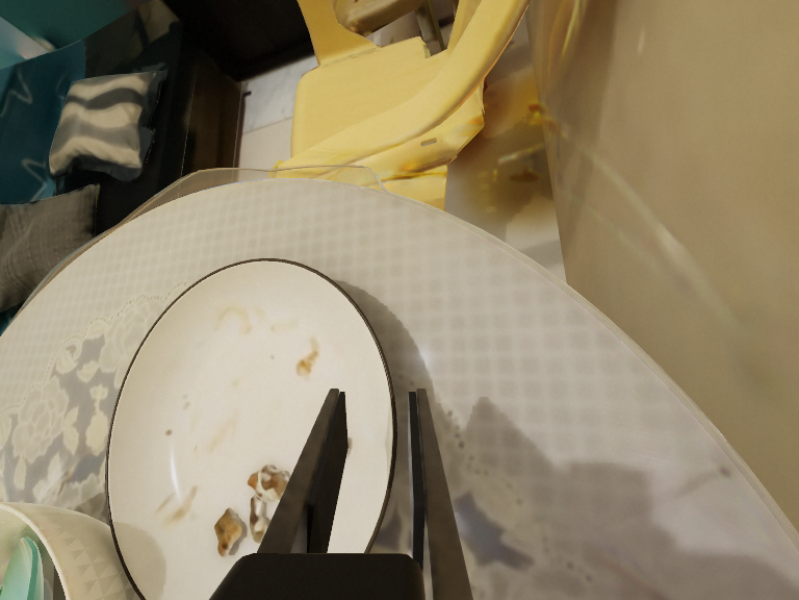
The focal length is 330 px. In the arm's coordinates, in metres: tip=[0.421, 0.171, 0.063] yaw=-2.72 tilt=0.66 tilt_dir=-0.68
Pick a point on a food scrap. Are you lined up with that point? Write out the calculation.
Food scrap: pixel (261, 484)
Going straight down, the gripper lands at: (393, 415)
Error right in the picture ≈ -0.092 m
Error up in the picture ≈ -0.044 m
Picture right, in the arm's axes = (cos(yaw), sin(yaw)) = (cos(-2.72), sin(-2.72)) = (-0.912, -0.409)
Picture up, in the arm's axes = (-sin(yaw), cos(yaw)) = (0.409, -0.912)
Move = error right × picture right + error up × picture up = -0.092 × (-0.912, -0.409) + (-0.044) × (0.409, -0.912) = (0.066, 0.078) m
New position = tip + move = (0.421, 0.171) + (0.066, 0.078) = (0.487, 0.249) m
Length of the move = √(0.066² + 0.078²) = 0.102 m
Lined up (within 0.02 m)? 0.102 ≥ 0.02, so no
